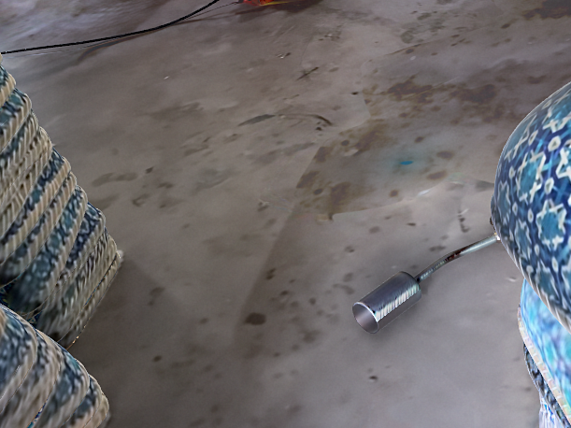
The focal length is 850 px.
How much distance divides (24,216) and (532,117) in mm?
637

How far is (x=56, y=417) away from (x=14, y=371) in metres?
0.087

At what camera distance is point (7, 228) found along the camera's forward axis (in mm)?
978

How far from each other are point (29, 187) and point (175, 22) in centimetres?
92.8

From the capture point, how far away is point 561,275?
53.6 centimetres

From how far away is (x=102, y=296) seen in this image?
115.0 centimetres

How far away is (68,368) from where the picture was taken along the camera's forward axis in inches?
35.91

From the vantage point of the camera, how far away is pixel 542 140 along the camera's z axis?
561mm

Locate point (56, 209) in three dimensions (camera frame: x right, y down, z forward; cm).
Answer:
(-28.7, -0.5, 105.3)

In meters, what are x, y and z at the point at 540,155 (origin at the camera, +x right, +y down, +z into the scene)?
(0.163, -0.037, 0.558)

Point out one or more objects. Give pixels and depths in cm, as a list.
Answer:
- handheld gas torch [405, 292]: 93.9 cm

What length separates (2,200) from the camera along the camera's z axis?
97.0 centimetres

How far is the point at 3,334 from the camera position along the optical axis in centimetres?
82.4

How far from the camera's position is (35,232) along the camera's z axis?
1018 millimetres
